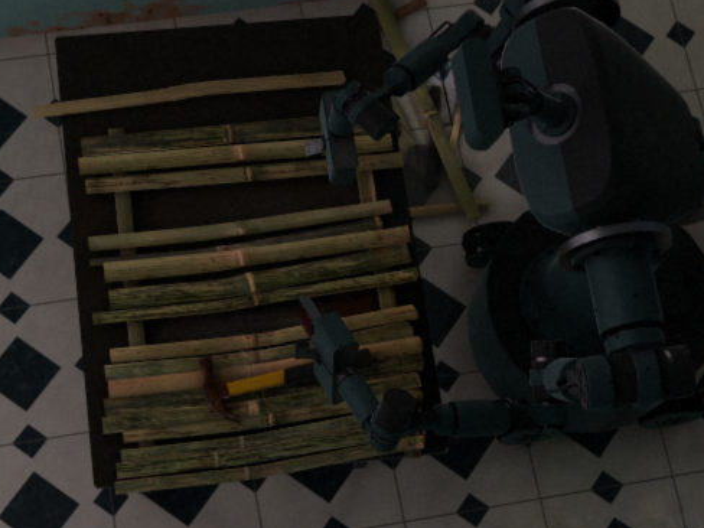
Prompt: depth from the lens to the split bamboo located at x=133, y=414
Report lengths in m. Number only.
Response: 2.58

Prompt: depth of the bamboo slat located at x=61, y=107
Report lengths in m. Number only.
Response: 2.79

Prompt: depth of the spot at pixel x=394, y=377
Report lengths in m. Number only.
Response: 2.65

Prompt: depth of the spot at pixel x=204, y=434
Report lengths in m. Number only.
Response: 2.60

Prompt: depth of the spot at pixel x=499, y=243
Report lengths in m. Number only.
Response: 3.05

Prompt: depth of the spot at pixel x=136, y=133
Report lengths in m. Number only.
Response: 2.77

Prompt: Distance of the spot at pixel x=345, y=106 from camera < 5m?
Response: yes

